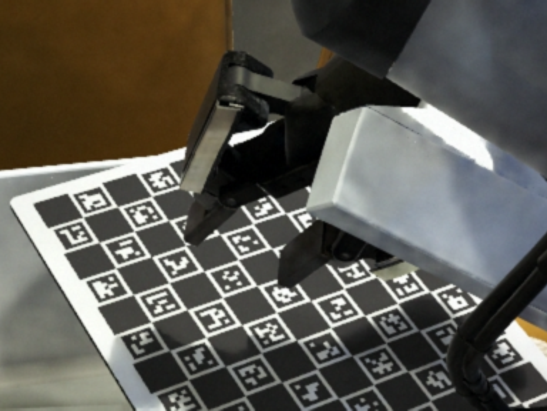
Measured from the camera, point (24, 287) is 34.7 inches away.
Measured from the camera, point (80, 100) is 36.3 inches away.
Measured from the camera, point (94, 79) is 36.0 inches away.
Measured from the camera, point (197, 284) is 30.6 inches away.
Measured from the camera, point (452, 57) is 15.6 inches away.
Measured from the camera, point (315, 226) is 27.3 inches away.
The camera sees point (457, 216) at a depth of 20.5 inches.
Point (457, 216) and point (315, 226) sit about 7.1 inches from each other.
